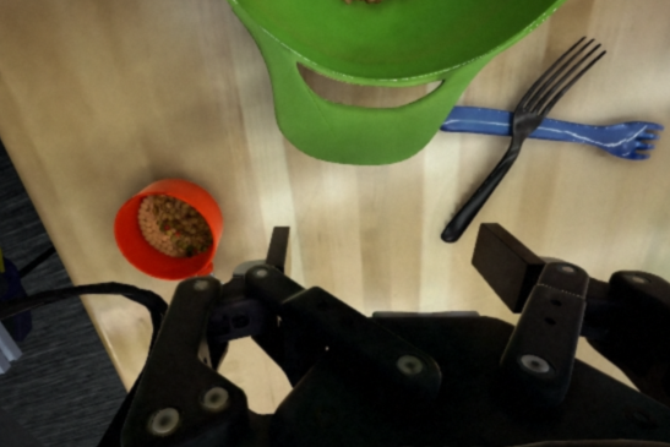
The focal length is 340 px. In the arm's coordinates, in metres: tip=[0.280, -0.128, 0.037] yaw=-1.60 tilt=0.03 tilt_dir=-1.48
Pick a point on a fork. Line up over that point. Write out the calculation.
Fork: at (458, 227)
Going straight down, the gripper lands at: (344, 172)
Error right in the picture ≈ 0.095 m
Error up in the picture ≈ -0.048 m
Picture right, in the arm's axes = (cos(yaw), sin(yaw)) = (cos(-1.60), sin(-1.60)) = (-0.029, -1.000)
Picture up, in the arm's axes = (-sin(yaw), cos(yaw)) = (1.000, -0.029)
Move = error right × picture right + error up × picture up = 0.095 × (-0.029, -1.000) + (-0.048) × (1.000, -0.029) = (-0.051, -0.094) m
Goal = tip + move = (0.280, -0.128) + (-0.051, -0.094) = (0.229, -0.222) m
Distance to move = √((-0.051)² + (-0.094)²) = 0.107 m
Lined up to begin with (within 0.02 m)? 0.107 ≥ 0.02, so no
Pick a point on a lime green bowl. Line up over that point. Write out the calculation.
Lime green bowl: at (372, 58)
Going straight down, the gripper lands at: (344, 172)
Error right in the picture ≈ 0.008 m
Error up in the picture ≈ 0.078 m
Picture right, in the arm's axes = (cos(yaw), sin(yaw)) = (cos(-1.60), sin(-1.60)) = (-0.029, -1.000)
Picture up, in the arm's axes = (-sin(yaw), cos(yaw)) = (1.000, -0.029)
Move = error right × picture right + error up × picture up = 0.008 × (-0.029, -1.000) + 0.078 × (1.000, -0.029) = (0.078, -0.010) m
Goal = tip + move = (0.280, -0.128) + (0.078, -0.010) = (0.358, -0.138) m
Distance to move = √(0.078² + (-0.010)²) = 0.079 m
Lined up to begin with (within 0.02 m)? 0.079 ≥ 0.02, so no
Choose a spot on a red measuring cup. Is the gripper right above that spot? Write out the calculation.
Red measuring cup: at (150, 255)
Going straight down, the gripper lands at: (344, 172)
Error right in the picture ≈ -0.158 m
Error up in the picture ≈ -0.060 m
Picture right, in the arm's axes = (cos(yaw), sin(yaw)) = (cos(-1.60), sin(-1.60)) = (-0.029, -1.000)
Picture up, in the arm's axes = (-sin(yaw), cos(yaw)) = (1.000, -0.029)
Move = error right × picture right + error up × picture up = -0.158 × (-0.029, -1.000) + (-0.060) × (1.000, -0.029) = (-0.055, 0.160) m
Goal = tip + move = (0.280, -0.128) + (-0.055, 0.160) = (0.225, 0.032) m
Distance to move = √((-0.055)² + 0.160²) = 0.169 m
Lined up (within 0.02 m)? 0.169 ≥ 0.02, so no
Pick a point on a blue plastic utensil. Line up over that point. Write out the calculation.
Blue plastic utensil: at (626, 135)
Going straight down, the gripper lands at: (344, 172)
Error right in the picture ≈ 0.200 m
Error up in the picture ≈ 0.025 m
Picture right, in the arm's axes = (cos(yaw), sin(yaw)) = (cos(-1.60), sin(-1.60)) = (-0.029, -1.000)
Picture up, in the arm's axes = (-sin(yaw), cos(yaw)) = (1.000, -0.029)
Move = error right × picture right + error up × picture up = 0.200 × (-0.029, -1.000) + 0.025 × (1.000, -0.029) = (0.019, -0.201) m
Goal = tip + move = (0.280, -0.128) + (0.019, -0.201) = (0.299, -0.329) m
Distance to move = √(0.019² + (-0.201)²) = 0.202 m
Lined up to begin with (within 0.02 m)? 0.202 ≥ 0.02, so no
